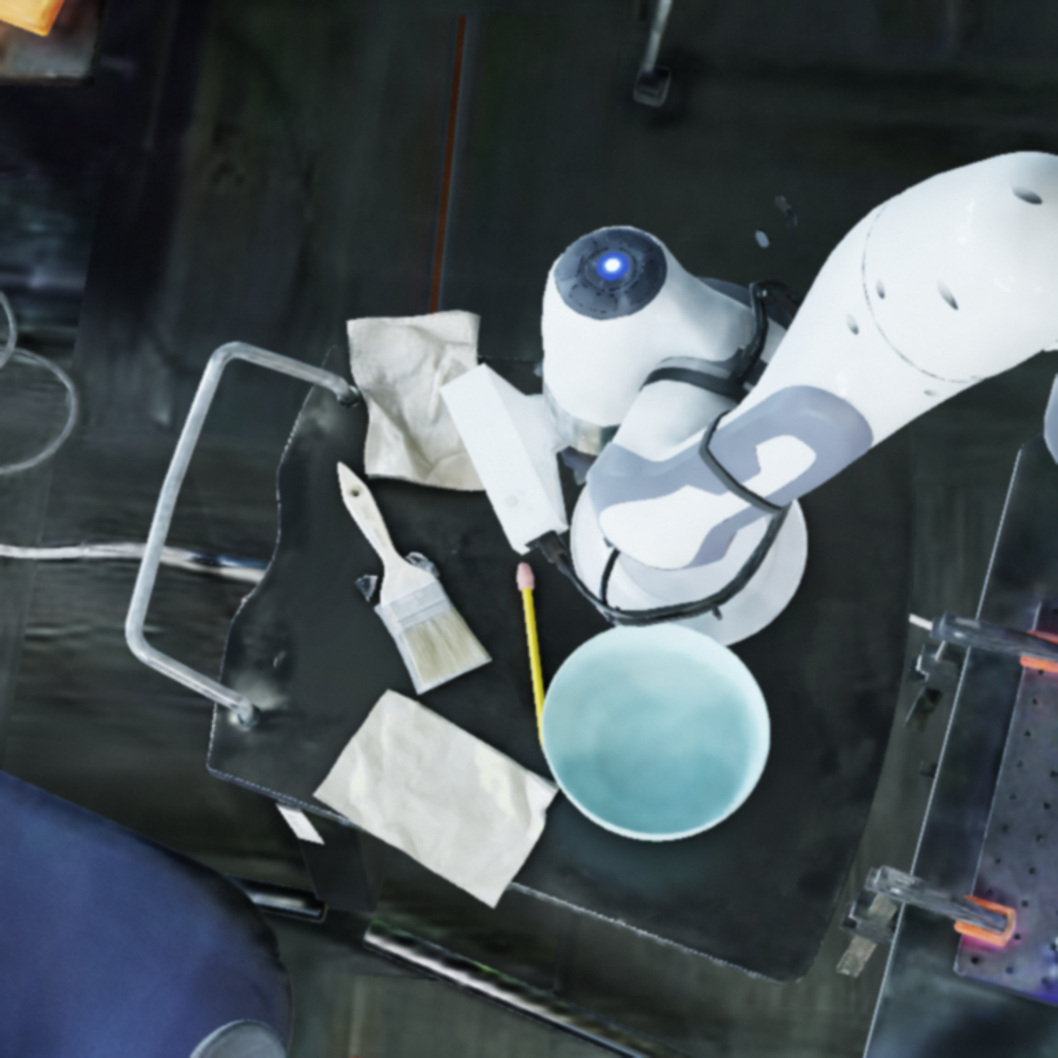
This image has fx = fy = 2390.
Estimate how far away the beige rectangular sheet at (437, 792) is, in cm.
186.0
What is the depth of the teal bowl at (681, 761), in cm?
179.5
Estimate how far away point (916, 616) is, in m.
2.64
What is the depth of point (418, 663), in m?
1.87
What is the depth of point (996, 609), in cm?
182.4
